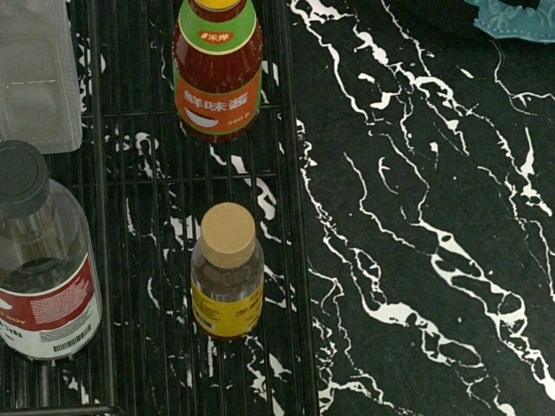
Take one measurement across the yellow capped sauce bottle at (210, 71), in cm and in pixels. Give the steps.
Real size ≈ 5.1 cm
Edges: (173, 71), (261, 71)
Size in pixels = 261 - 173 = 88 px
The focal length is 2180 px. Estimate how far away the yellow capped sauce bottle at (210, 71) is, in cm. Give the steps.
Depth = focal length * real size / size in pixels = 2180 * 5.1 / 88 = 126.3 cm
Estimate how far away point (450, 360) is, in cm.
143.8
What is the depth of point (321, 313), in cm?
144.6
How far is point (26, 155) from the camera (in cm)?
106.1
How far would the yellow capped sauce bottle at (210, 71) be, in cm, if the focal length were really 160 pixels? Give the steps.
Depth = focal length * real size / size in pixels = 160 * 5.1 / 88 = 9.3 cm
